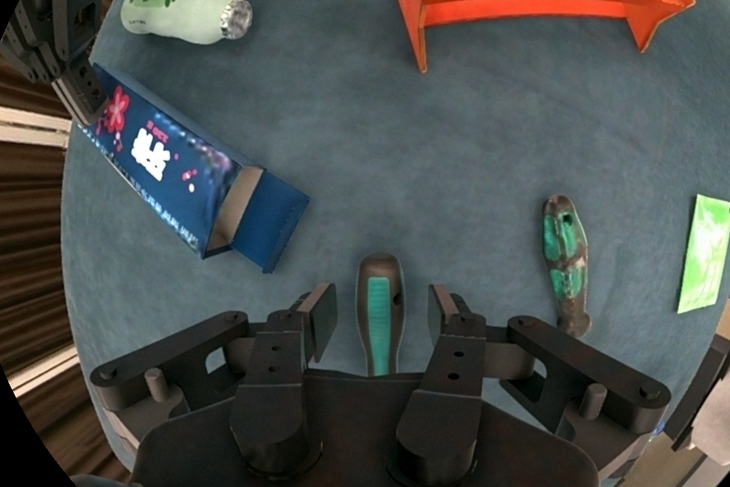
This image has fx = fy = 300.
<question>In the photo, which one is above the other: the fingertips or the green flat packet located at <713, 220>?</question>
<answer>the green flat packet located at <713, 220></answer>
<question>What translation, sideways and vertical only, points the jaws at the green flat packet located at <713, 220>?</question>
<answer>27.9 centimetres right and 3.1 centimetres up</answer>
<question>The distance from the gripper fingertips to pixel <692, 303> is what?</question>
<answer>27.1 centimetres</answer>
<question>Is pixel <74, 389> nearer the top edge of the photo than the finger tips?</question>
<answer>no</answer>
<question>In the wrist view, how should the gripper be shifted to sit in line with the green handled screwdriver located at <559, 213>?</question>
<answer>8.9 centimetres right and 4.2 centimetres up</answer>
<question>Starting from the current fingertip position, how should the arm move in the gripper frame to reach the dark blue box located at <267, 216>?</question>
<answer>6.3 centimetres left, 3.9 centimetres up and 2.2 centimetres forward</answer>
